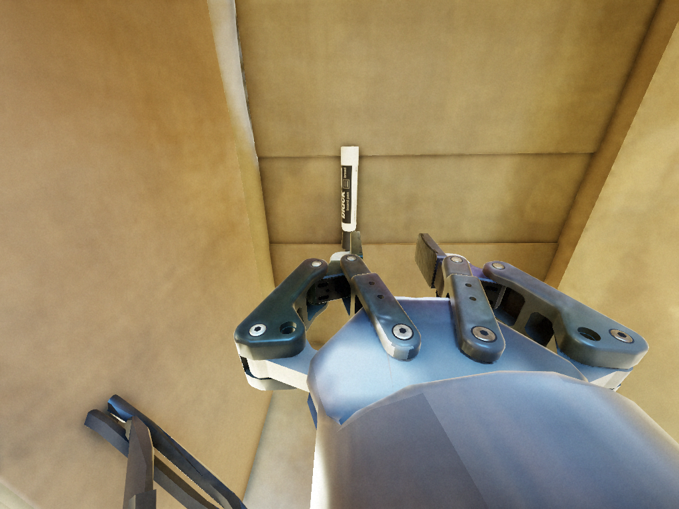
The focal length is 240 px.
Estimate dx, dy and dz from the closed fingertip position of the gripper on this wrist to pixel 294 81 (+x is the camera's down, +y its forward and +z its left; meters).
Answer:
(-0.160, 0.061, 0.078)

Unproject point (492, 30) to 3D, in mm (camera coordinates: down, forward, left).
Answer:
(-202, 215, -138)

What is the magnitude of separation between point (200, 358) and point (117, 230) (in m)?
0.09

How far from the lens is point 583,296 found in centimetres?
21.4

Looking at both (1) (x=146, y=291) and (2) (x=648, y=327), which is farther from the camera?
(2) (x=648, y=327)

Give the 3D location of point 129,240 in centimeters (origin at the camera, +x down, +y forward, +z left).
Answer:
(-0.6, 9.9, 8.7)

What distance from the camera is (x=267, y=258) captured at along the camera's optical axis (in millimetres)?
303

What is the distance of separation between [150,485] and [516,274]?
15.3cm

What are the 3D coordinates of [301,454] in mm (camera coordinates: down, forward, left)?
(200, 238, 38)

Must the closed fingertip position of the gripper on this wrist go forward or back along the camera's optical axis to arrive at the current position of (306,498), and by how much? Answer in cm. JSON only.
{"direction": "forward", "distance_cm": 4.1}

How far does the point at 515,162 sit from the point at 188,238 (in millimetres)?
324

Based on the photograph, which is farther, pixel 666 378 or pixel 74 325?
pixel 666 378

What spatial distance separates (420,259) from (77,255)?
16.2 cm

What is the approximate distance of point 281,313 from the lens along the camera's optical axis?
0.09 m

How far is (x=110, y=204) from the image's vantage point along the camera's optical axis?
9.1 cm

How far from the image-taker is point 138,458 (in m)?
0.07

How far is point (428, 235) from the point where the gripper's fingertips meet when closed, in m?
0.03

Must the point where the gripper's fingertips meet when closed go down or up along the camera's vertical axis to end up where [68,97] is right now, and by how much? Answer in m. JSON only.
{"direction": "up", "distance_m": 0.043}

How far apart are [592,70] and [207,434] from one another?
44.5cm

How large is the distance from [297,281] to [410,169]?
8.66 inches

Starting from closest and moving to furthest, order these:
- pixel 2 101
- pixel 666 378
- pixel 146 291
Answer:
pixel 2 101, pixel 146 291, pixel 666 378

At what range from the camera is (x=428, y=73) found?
0.750 ft

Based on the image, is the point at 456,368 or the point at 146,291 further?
the point at 146,291

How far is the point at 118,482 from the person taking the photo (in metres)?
0.10

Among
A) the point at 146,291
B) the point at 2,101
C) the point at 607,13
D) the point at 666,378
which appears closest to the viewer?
the point at 2,101

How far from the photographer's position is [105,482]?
0.09 meters

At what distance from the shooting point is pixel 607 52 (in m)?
0.22
